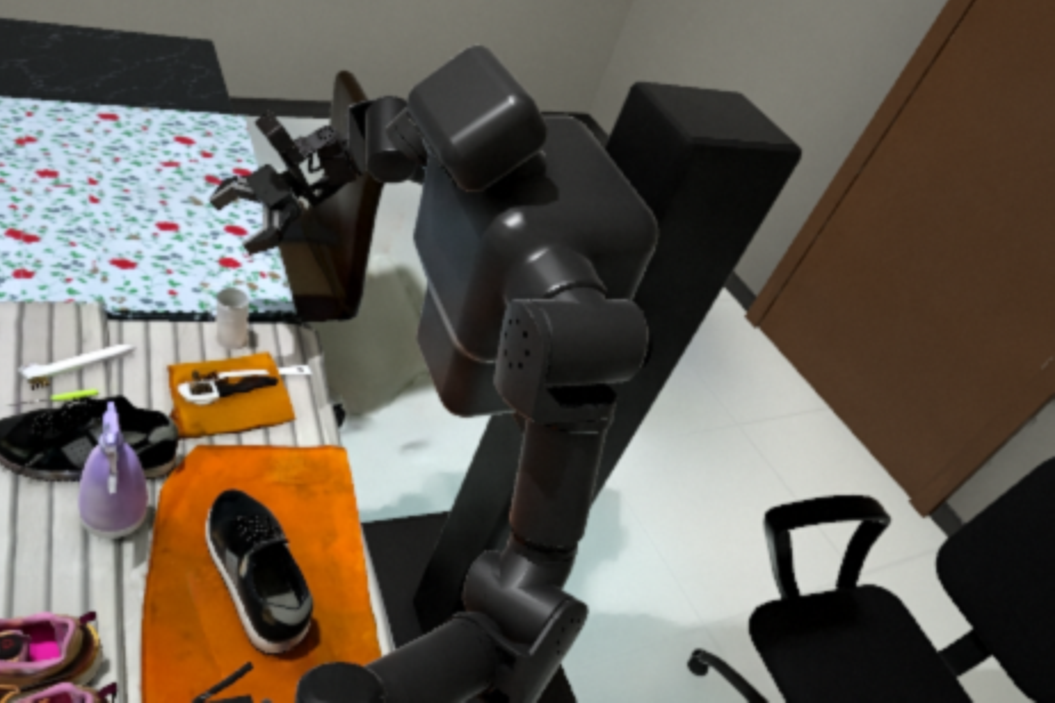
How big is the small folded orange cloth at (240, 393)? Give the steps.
Real span ≈ 17.4 cm
Edge pixels: (174, 403), (284, 388)
Span in pixels = √((284 - 174)² + (403 - 388)²) = 111 px
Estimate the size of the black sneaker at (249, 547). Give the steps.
Real span ≈ 23.3 cm
Edge pixels: (223, 490), (294, 648)
Span in pixels = √((294 - 223)² + (648 - 490)²) = 173 px
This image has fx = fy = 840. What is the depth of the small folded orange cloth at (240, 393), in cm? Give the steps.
Distance = focal length · real span / span in pixels = 840 · 17.4 / 111 = 131.7 cm
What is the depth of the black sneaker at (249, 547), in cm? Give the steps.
Distance = focal length · real span / span in pixels = 840 · 23.3 / 173 = 113.1 cm
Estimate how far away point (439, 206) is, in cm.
100.3
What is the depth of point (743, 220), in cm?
104.0
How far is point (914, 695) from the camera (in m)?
1.683
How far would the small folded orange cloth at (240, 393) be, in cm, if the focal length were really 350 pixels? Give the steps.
Distance = focal length · real span / span in pixels = 350 · 17.4 / 111 = 54.9 cm
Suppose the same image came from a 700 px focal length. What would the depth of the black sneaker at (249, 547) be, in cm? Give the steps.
Distance = focal length · real span / span in pixels = 700 · 23.3 / 173 = 94.3 cm
